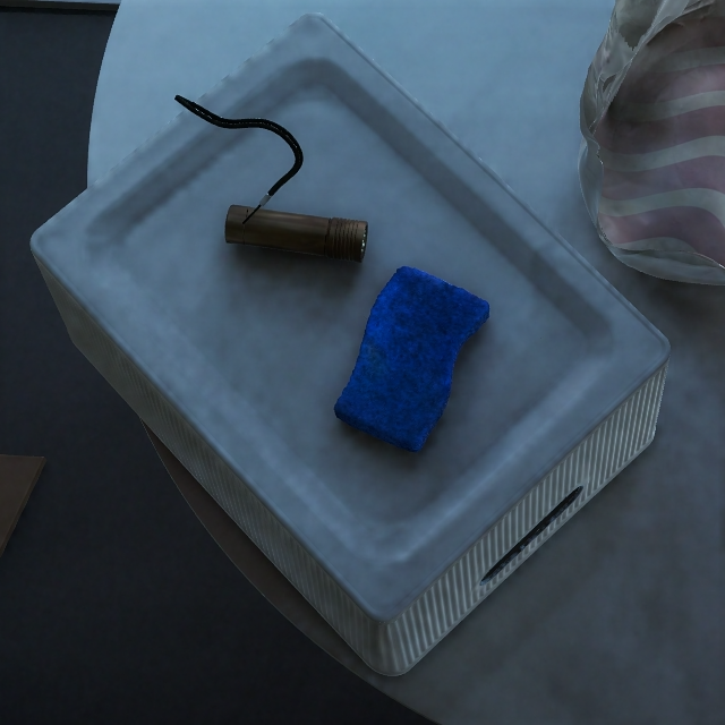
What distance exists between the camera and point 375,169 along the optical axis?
3.539 feet

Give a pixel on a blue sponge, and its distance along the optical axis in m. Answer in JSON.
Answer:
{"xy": [397, 357], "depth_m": 1.013}

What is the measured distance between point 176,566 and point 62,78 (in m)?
0.685

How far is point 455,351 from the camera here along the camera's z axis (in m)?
1.016

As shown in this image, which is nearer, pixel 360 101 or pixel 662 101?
pixel 360 101

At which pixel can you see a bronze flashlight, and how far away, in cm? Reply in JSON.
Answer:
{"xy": [324, 233], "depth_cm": 103.6}

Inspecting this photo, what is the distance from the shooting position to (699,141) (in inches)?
49.26

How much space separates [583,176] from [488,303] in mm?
187

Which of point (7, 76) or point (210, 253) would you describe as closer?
point (210, 253)

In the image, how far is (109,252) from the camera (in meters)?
1.063

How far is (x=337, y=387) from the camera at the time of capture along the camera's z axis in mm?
1028

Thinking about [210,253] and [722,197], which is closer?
[210,253]

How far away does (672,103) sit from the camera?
126.3cm

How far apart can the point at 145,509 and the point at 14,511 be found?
6.14 inches

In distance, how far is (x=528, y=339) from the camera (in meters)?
1.035

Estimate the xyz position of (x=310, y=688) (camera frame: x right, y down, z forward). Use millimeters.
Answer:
(-60, 378, 1849)

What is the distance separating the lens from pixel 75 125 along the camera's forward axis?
6.895 ft

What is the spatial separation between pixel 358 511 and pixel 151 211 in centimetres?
25.1

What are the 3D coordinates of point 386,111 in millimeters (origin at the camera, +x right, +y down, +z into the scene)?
(17, -171, 1086)
